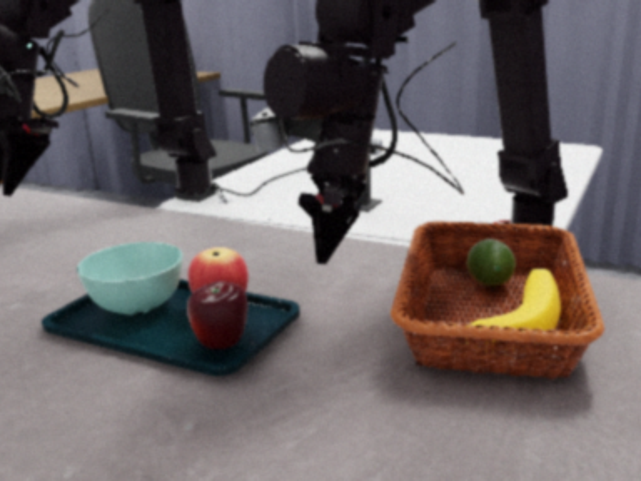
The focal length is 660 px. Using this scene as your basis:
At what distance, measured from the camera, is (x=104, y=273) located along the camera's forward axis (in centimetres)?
82.7

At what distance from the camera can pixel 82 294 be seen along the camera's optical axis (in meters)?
0.857

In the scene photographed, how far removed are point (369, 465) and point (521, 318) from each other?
220 millimetres

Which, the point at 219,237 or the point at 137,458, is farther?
the point at 219,237

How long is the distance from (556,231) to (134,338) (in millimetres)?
527

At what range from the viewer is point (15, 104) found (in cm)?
85.5

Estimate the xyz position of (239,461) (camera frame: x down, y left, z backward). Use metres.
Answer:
(0.181, 0.066, -0.544)

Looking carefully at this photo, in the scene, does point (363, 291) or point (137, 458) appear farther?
point (363, 291)

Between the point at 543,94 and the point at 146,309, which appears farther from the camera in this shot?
the point at 543,94

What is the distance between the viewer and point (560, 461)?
0.524 m

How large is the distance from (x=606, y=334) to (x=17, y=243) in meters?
0.852

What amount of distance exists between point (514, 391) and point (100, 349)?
0.433 metres

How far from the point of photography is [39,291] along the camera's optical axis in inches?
34.33

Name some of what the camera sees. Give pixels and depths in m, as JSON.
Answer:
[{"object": "green avocado", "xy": [491, 256], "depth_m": 0.774}, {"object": "teal green bowl", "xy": [157, 279], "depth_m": 0.754}, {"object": "dark purple fruit", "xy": [211, 316], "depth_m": 0.674}]

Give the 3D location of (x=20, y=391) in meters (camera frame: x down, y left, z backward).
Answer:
(0.146, 0.290, -0.656)

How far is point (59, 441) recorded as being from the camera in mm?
580

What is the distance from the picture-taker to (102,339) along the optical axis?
0.721 metres

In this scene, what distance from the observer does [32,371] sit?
2.262ft
